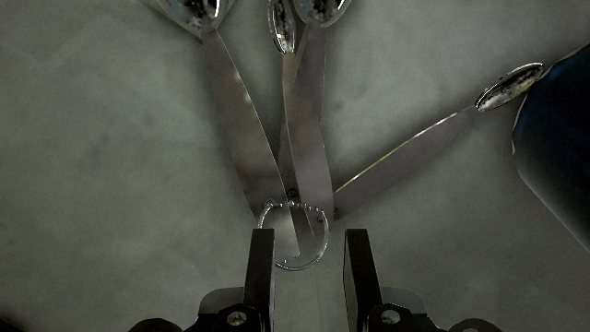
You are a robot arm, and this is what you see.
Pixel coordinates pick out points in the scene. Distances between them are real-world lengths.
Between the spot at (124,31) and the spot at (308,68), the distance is 6.6 cm.
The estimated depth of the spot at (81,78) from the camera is 19.8 cm.
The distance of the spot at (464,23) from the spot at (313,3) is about 5.9 cm.
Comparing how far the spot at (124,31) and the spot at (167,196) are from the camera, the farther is the spot at (167,196).
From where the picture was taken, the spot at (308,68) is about 19.6 cm away.
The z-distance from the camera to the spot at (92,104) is 20.2 cm.
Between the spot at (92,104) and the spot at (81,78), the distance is 1.0 cm.
